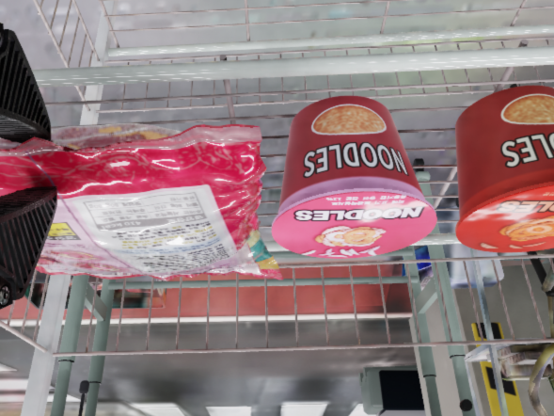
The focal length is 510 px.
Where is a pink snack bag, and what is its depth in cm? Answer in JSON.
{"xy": [190, 218], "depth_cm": 21.4}
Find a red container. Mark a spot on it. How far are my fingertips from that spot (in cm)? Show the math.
Where the fingertips would meet: pixel (38, 165), depth ~ 19.7 cm
Red container: pixel (522, 201), depth ~ 26.7 cm
Ahead = object depth - fingertip depth = 26.7 - 19.7 = 7.0 cm
Right of the fingertips ~ 22.2 cm
Down from the fingertips ~ 1.9 cm
Straight-line distance = sqrt(ahead**2 + right**2 + down**2) = sqrt(7.0**2 + 22.2**2 + 1.9**2) = 23.4 cm
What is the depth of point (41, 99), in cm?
17.8
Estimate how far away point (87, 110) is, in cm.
58.4
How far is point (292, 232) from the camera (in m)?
0.299
